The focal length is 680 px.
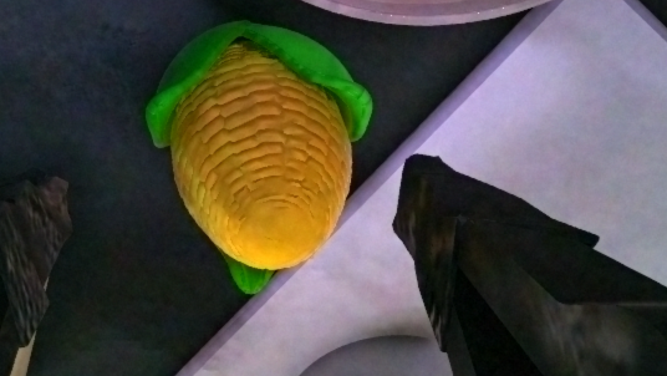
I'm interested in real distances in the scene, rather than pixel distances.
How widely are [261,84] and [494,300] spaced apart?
0.06m

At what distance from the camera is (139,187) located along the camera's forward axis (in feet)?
0.66

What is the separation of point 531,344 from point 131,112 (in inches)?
5.38

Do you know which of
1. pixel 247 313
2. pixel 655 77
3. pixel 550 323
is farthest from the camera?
pixel 247 313

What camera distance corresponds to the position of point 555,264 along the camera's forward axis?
3.57 inches

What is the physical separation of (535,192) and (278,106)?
0.10 metres

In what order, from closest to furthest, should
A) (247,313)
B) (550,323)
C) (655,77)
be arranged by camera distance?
1. (550,323)
2. (655,77)
3. (247,313)

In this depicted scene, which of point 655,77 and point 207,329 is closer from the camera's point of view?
point 655,77

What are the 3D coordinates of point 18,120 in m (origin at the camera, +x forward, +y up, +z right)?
(0.186, 0.019, -0.091)

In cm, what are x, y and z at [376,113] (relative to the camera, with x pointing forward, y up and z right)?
(19.8, 2.2, 1.2)

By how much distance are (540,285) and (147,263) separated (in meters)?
0.15

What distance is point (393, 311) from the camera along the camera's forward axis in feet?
0.74

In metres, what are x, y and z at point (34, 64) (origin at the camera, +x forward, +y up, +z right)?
(0.179, 0.034, -0.084)

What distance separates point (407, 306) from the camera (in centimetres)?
22.4

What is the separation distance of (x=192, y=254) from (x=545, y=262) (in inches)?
5.63

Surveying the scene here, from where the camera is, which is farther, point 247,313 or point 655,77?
point 247,313

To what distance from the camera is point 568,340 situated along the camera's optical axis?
0.08m

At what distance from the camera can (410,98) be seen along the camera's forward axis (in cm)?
19.7

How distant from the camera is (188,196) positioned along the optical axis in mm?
135

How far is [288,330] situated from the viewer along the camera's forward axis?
224mm

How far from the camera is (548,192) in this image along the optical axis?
20.9cm

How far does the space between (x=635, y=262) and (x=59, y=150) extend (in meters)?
0.18
